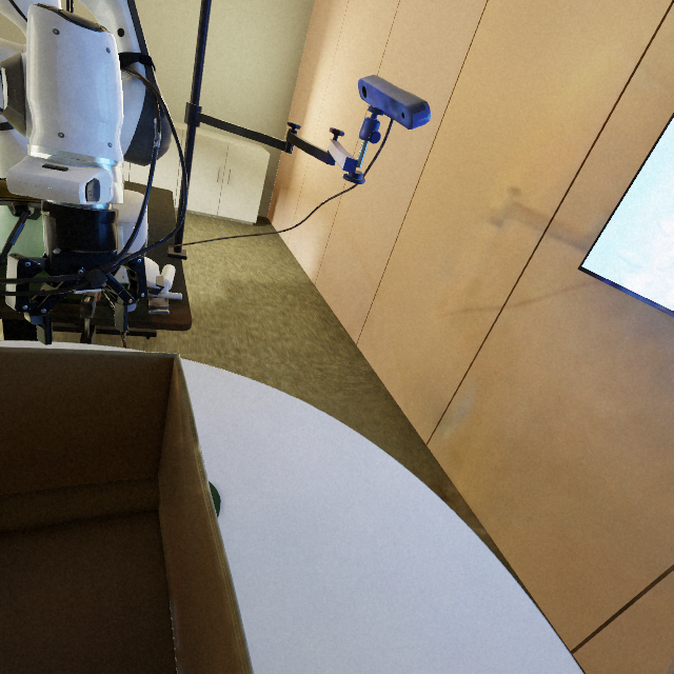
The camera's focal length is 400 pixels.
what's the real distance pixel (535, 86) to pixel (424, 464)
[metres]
1.63
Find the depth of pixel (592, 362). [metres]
1.30
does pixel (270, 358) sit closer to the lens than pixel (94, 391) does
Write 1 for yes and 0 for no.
0
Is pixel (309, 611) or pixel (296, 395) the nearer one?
pixel (309, 611)
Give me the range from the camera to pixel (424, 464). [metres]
1.86
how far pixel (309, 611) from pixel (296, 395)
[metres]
1.54
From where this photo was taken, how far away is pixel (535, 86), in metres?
1.55
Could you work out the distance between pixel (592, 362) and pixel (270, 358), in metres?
1.52
